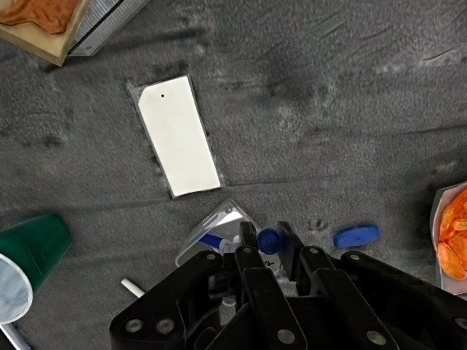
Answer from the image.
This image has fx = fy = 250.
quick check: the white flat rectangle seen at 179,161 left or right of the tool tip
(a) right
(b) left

(b) left

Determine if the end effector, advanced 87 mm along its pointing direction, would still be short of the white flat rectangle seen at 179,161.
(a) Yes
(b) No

(a) Yes

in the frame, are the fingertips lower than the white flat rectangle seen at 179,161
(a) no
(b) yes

(b) yes

